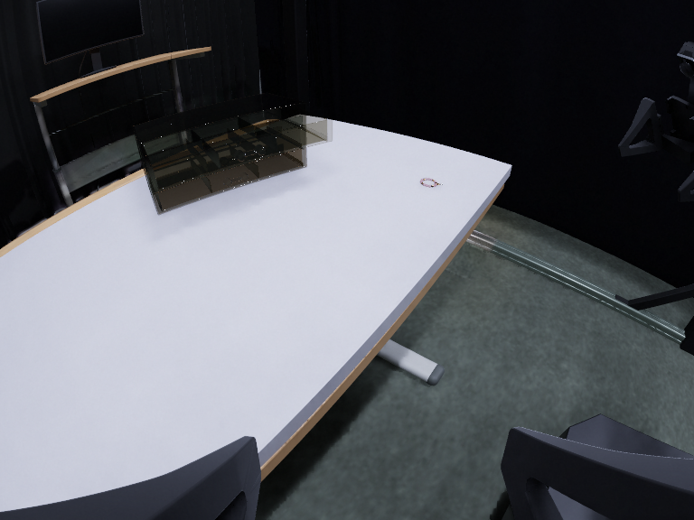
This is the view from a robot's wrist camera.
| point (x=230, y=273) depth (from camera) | 32.8 centimeters |
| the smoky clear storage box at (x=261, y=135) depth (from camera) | 37.4 centimeters |
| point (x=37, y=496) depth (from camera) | 13.6 centimeters |
